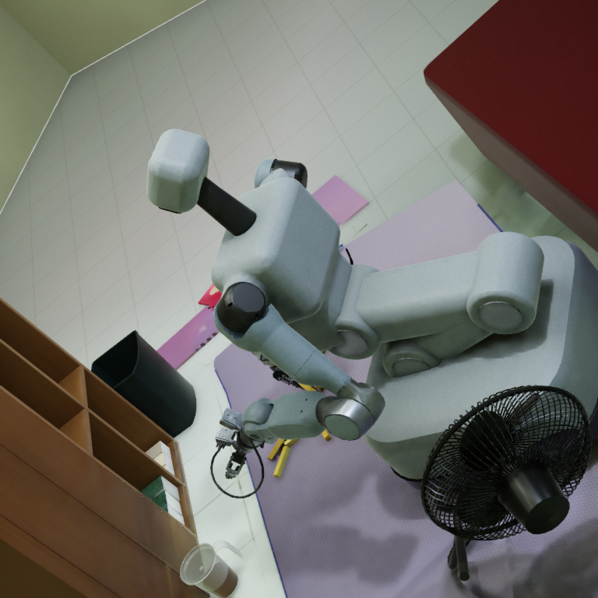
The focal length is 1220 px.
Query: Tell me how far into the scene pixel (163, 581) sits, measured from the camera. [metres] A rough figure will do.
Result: 3.2 meters.
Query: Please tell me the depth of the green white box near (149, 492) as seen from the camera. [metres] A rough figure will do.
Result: The camera is 3.7 meters from the green white box near (149, 492).
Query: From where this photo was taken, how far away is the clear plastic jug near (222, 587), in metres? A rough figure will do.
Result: Roughly 3.3 meters.
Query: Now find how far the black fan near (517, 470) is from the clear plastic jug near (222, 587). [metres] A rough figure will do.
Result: About 1.2 meters.
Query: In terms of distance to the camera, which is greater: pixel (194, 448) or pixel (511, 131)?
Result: Pixel (194, 448) is farther.
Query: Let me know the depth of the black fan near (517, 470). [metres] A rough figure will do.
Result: It's about 2.4 meters away.
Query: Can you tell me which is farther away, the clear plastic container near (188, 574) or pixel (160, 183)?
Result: It would be the clear plastic container near (188, 574).
